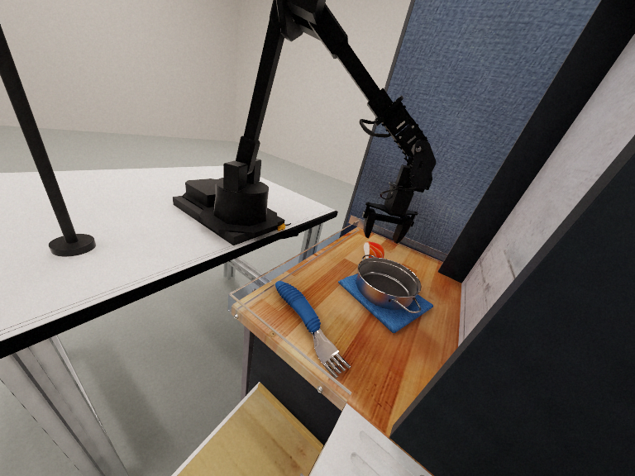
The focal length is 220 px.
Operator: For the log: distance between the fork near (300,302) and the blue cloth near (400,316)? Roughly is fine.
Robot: Approx. 6 inches
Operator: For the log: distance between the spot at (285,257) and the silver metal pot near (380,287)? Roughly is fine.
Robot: Approx. 40 inches
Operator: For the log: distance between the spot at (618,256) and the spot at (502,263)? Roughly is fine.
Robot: Approx. 10 inches
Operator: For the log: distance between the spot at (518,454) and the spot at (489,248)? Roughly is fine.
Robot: Approx. 13 inches
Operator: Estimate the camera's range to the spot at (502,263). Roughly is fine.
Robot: Approx. 12 inches
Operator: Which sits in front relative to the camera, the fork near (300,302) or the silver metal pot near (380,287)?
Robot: The fork
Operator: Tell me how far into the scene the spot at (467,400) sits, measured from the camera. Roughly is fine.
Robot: Approx. 5 inches
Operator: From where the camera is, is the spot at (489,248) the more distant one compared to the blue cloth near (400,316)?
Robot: Yes
